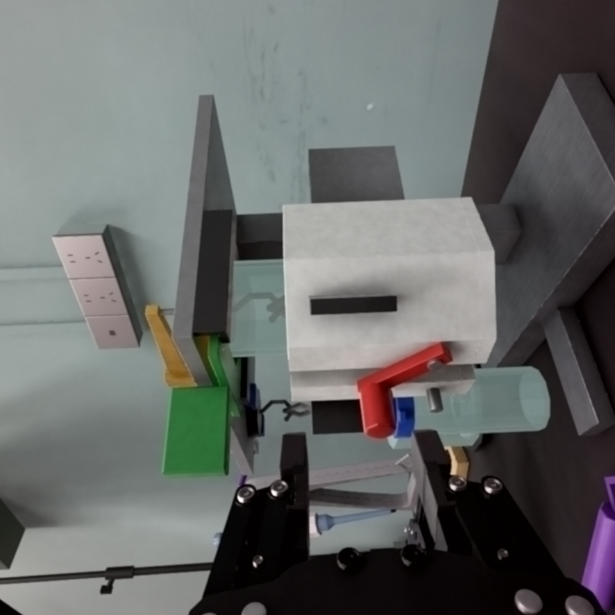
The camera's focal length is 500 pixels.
The spot at (578,611) sits 0.107 m from the camera.
The distance separating the spot at (578,611) and the spot at (217,466) is roughly 0.133 m.
The distance between the lens and the spot at (217,466) is 0.202 m.
The distance between the lens and the spot at (263,566) is 0.126 m.
